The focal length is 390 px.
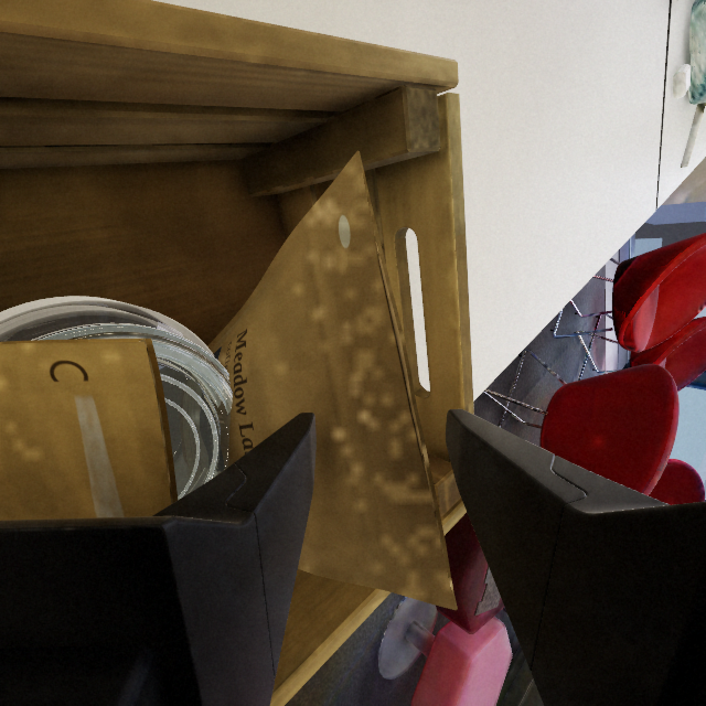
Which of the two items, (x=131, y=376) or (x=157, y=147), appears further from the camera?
(x=157, y=147)

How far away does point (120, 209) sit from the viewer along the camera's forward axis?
0.197 metres

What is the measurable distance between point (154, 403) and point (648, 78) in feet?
3.377

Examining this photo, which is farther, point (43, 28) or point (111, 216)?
point (111, 216)

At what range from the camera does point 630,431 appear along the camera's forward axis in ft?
4.861

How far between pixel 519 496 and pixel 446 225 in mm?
133

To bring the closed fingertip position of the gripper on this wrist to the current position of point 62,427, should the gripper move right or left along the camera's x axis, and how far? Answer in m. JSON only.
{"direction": "left", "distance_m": 0.067}

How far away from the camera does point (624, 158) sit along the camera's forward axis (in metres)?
0.717

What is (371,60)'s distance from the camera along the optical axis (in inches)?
5.05

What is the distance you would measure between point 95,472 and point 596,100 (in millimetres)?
775

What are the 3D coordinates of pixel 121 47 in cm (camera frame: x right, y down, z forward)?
(-5.0, -6.6, 8.5)

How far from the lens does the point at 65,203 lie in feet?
0.598

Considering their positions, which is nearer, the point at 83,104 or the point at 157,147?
the point at 83,104

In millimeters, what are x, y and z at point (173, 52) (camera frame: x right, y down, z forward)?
(-42, -70, 91)

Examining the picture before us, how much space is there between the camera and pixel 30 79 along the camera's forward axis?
0.310ft

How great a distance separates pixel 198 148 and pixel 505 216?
1.261 ft

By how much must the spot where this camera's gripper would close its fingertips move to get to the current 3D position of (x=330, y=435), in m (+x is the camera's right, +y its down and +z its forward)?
(-0.015, 0.005, 0.013)

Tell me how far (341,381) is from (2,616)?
0.290ft

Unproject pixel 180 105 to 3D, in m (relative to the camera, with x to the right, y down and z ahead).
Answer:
(-0.059, -0.085, 0.135)

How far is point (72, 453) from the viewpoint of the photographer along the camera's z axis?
8.1 centimetres

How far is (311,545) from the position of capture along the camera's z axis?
14.0 centimetres

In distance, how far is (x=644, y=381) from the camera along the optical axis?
1.570m

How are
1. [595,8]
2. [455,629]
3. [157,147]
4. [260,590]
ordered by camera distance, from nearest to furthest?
1. [260,590]
2. [157,147]
3. [595,8]
4. [455,629]

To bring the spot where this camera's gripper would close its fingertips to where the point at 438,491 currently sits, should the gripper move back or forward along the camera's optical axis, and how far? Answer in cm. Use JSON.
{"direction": "forward", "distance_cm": 9.2}

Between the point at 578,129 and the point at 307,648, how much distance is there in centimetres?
69.1

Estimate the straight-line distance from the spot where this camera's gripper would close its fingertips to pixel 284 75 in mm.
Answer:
109

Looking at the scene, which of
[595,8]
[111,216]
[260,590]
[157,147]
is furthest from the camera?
[595,8]
